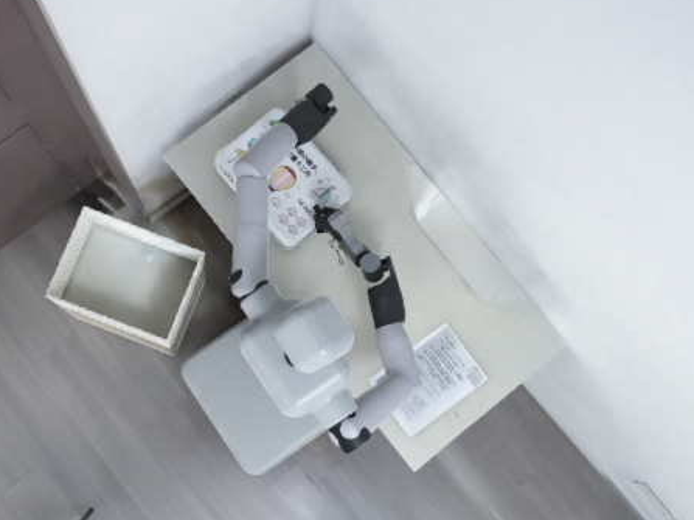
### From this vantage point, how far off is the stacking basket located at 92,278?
3.03 meters.

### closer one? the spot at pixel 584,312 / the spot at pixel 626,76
The spot at pixel 626,76.

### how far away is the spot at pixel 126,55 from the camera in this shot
2.13 meters.

